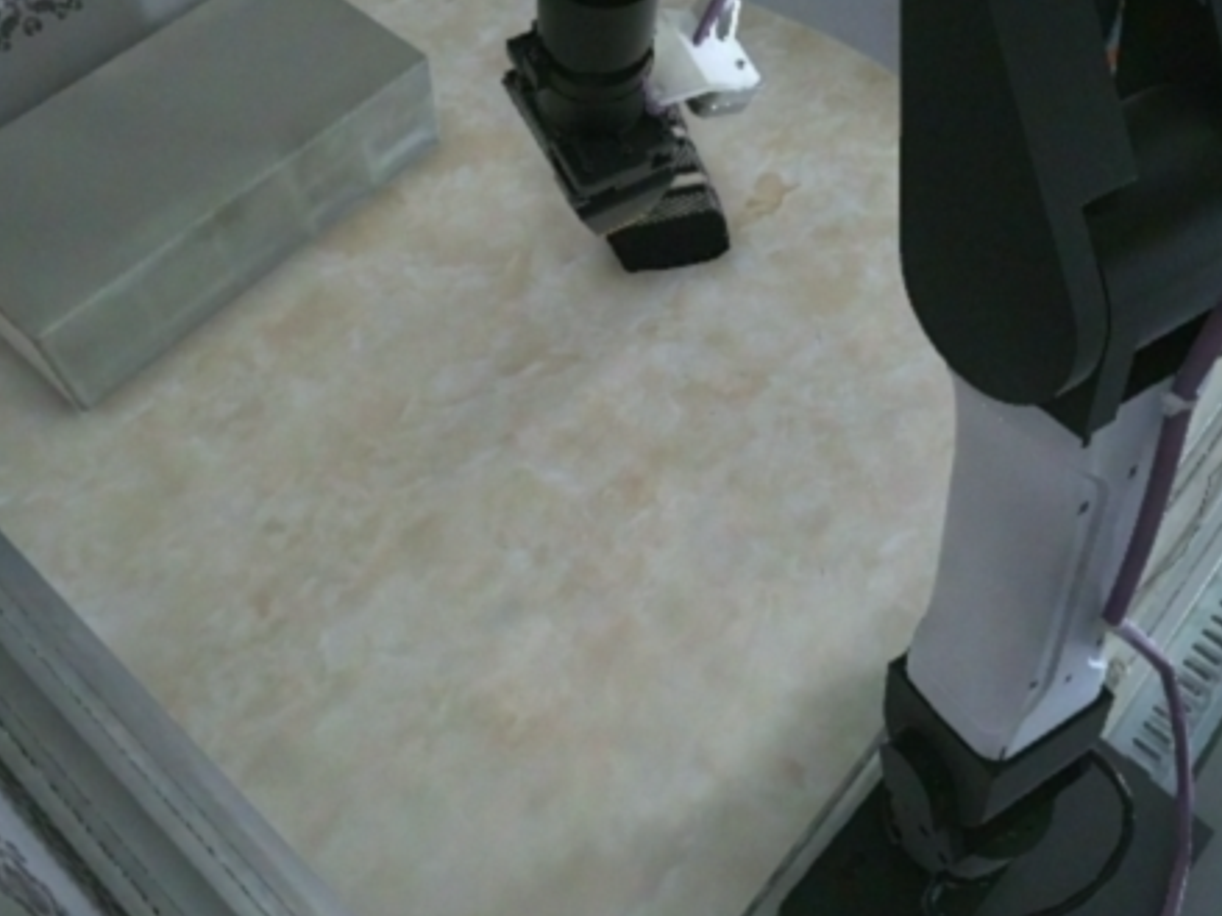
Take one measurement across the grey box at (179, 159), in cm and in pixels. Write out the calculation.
Actual size ≈ 17.1 cm
Edges: (106, 64), (267, 275)
Size in pixels = √((267 − 106)² + (275 − 64)²) = 265 px
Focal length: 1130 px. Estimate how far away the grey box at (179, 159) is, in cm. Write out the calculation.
Depth = focal length × actual size / size in pixels = 1130 × 17.1 / 265 = 72.9 cm
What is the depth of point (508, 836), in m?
0.574
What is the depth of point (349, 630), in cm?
62.8
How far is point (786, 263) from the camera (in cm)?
77.1
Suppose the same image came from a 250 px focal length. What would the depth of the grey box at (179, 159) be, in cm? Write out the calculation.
Depth = focal length × actual size / size in pixels = 250 × 17.1 / 265 = 16.1 cm
